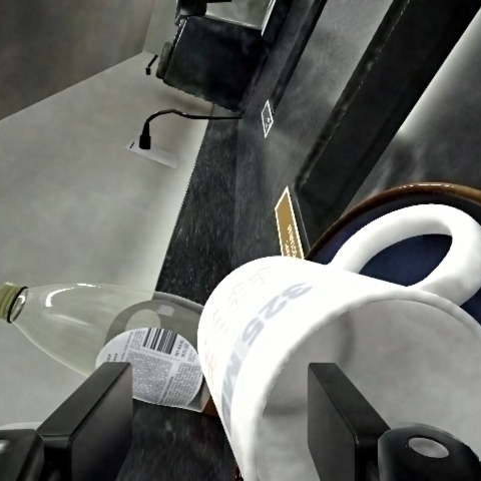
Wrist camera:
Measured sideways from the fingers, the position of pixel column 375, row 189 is 9.8 cm right.
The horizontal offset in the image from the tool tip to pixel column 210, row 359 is 0.5 cm left.
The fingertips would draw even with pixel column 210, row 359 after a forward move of 4.6 cm.
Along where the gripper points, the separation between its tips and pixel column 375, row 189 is 14.6 cm.
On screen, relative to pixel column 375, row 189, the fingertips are lower.
